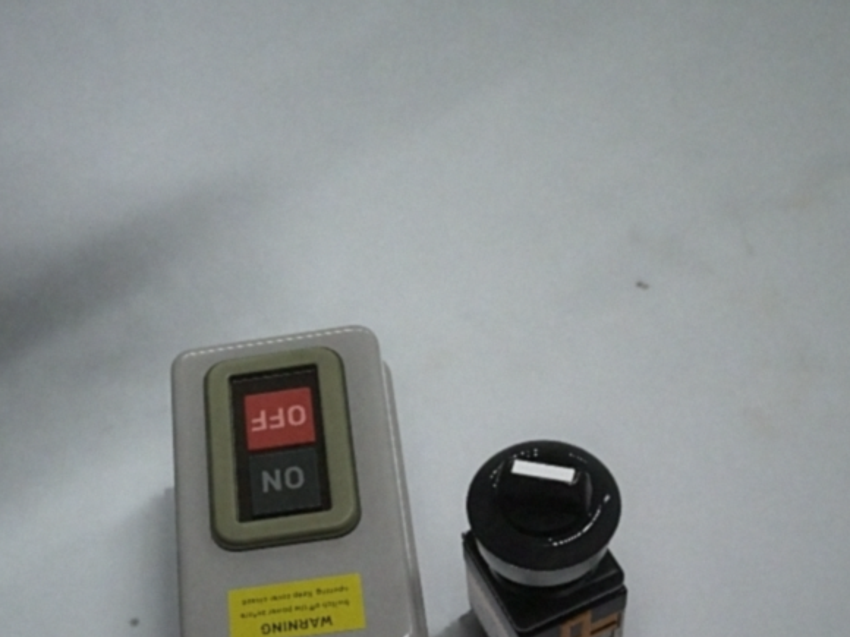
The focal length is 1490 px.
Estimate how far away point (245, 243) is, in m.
0.462
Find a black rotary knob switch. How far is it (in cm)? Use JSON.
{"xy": [525, 541], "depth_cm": 31.6}
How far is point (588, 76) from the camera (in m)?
0.484
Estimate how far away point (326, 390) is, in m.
0.357
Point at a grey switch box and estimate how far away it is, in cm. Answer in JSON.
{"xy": [296, 552], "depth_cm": 33.6}
